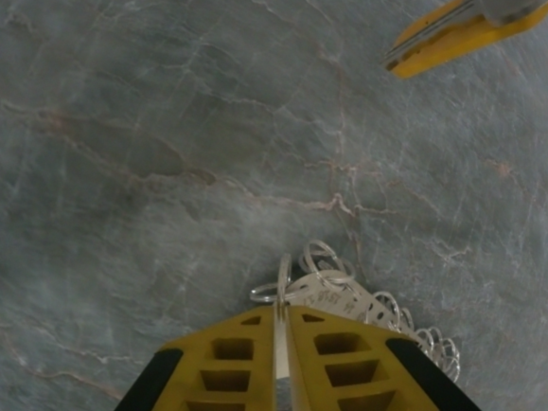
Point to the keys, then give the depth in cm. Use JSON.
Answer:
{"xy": [470, 20], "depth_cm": 4.6}

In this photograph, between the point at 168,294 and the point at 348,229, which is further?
the point at 348,229

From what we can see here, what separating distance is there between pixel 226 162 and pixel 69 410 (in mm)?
133

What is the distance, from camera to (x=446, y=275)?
167 millimetres

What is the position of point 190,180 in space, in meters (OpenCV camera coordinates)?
(-0.032, -0.009, 0.116)

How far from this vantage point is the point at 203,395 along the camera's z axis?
0.04 meters

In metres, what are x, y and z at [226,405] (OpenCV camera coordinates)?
(-0.008, 0.033, 0.044)

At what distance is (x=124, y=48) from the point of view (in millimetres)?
104

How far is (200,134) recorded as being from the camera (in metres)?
0.12

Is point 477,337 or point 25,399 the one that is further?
point 477,337

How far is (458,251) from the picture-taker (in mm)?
170

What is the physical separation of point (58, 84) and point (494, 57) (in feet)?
0.93

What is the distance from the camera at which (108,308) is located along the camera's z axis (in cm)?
10.6

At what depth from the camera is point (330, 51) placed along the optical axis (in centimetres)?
13.5

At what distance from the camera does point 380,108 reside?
14.5 cm

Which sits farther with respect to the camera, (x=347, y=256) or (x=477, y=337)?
(x=477, y=337)

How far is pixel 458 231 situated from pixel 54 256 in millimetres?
209

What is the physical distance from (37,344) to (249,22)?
0.539 feet
